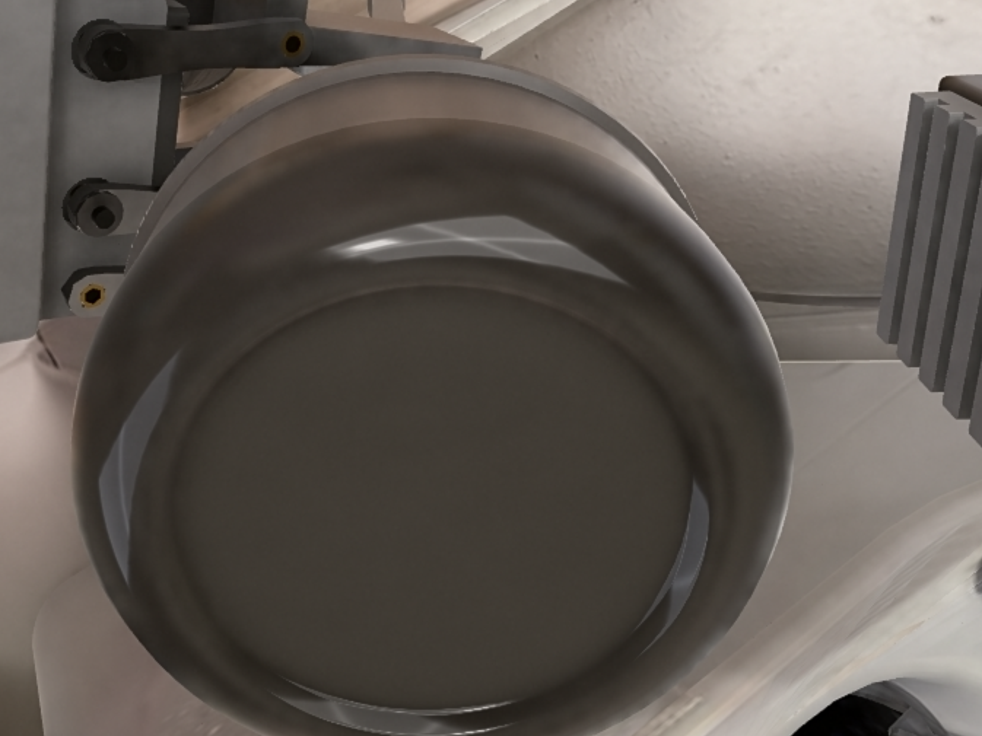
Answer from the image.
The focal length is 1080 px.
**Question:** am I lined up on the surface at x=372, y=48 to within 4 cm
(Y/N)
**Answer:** Y

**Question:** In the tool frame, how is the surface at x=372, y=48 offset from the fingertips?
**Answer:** left by 0.6 cm / down by 1.9 cm / forward by 16.1 cm

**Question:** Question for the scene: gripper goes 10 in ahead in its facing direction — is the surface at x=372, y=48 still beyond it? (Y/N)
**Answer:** N

